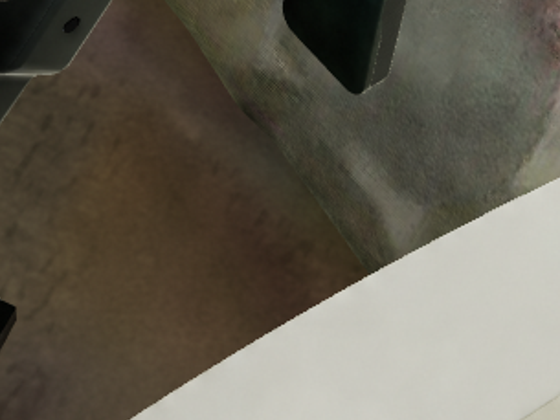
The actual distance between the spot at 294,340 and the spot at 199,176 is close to 766 mm.
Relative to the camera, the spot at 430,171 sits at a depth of 785 mm.
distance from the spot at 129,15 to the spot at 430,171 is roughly 409 mm
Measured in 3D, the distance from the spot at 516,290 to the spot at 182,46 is 807 mm.
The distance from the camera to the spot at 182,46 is 1149 mm.
